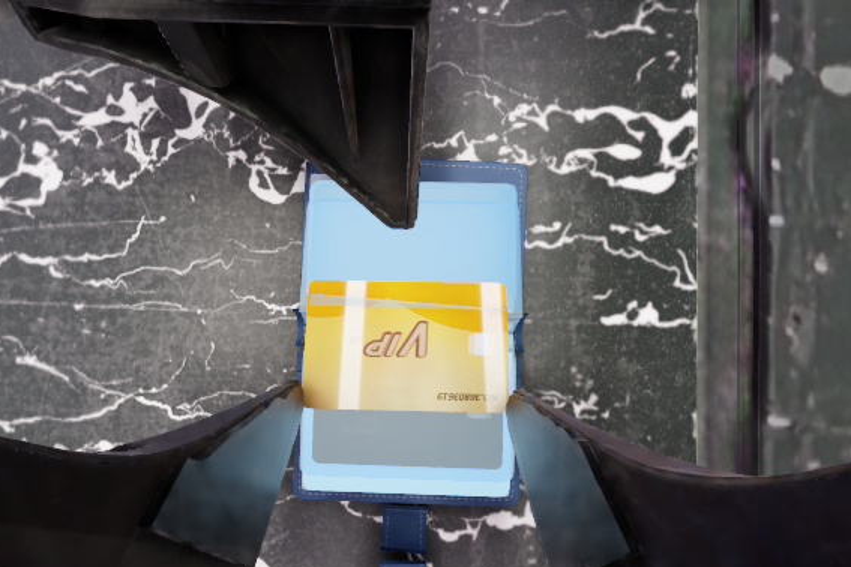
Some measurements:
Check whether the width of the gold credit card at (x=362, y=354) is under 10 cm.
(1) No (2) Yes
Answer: 2
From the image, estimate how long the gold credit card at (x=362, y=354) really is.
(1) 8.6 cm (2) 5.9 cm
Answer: 1
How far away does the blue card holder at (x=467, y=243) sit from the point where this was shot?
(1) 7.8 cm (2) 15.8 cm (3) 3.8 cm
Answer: 2
